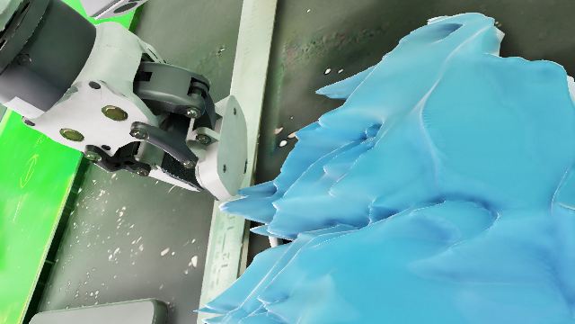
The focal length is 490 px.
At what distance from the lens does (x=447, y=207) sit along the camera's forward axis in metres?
0.203

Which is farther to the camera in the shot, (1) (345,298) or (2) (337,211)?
(2) (337,211)

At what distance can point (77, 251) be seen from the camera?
0.432m

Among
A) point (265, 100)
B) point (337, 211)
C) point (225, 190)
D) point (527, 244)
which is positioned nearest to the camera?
point (527, 244)

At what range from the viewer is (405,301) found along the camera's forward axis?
0.623ft

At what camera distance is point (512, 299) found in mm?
183

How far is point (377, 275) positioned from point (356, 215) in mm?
50

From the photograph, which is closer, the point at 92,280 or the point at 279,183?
the point at 279,183

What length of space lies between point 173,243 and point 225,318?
12.0cm

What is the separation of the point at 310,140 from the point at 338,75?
0.223 ft

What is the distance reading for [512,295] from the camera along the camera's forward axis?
184 mm

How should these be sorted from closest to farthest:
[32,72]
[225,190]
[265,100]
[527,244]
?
[527,244] < [32,72] < [225,190] < [265,100]

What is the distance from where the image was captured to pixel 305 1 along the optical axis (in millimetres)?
392

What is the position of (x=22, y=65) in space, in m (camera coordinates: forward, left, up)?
(0.212, 0.114, 0.042)

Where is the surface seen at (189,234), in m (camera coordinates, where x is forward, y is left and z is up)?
(0.345, 0.069, -0.051)

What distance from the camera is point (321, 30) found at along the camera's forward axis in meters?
0.360

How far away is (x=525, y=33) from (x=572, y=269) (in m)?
0.129

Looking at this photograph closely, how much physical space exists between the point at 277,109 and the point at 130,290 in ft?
0.553

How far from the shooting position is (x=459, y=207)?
0.202 metres

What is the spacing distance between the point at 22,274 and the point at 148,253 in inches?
6.93

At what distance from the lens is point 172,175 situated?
1.026ft

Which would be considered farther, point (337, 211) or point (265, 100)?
point (265, 100)

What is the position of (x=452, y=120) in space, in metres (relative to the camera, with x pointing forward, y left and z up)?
(0.216, -0.072, 0.018)
